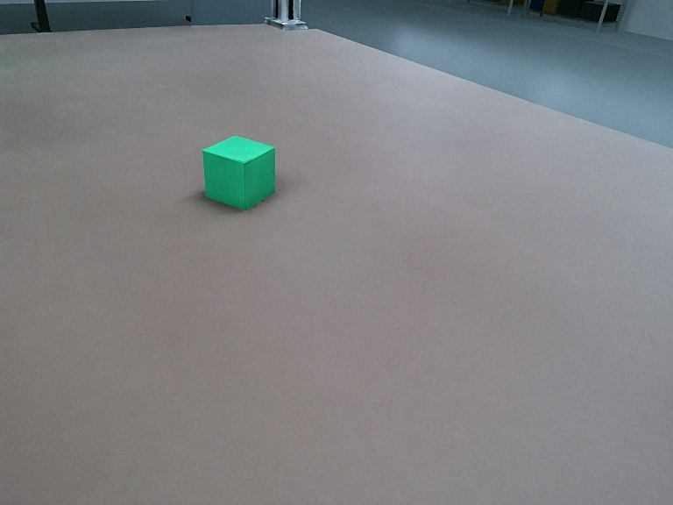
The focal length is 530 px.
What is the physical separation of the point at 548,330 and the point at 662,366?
0.176 ft

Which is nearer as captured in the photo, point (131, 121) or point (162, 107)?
point (131, 121)

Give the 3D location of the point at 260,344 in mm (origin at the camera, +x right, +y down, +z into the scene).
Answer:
(-36, 44, 253)

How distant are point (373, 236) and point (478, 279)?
0.239ft

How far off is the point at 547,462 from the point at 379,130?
374 mm

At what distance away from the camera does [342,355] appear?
0.25 m

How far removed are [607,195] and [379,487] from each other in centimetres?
33.3

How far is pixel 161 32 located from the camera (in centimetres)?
84.0

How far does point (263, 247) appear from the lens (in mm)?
326

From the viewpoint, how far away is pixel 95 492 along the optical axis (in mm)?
185

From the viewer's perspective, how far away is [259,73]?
26.37 inches

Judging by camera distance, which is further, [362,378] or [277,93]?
[277,93]

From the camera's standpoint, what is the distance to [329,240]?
338 millimetres

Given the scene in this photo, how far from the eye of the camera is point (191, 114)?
52.2 cm

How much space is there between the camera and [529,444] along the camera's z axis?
0.21 meters

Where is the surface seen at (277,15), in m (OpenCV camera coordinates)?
(-0.107, -0.428, 0.961)

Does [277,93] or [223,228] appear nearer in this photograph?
[223,228]
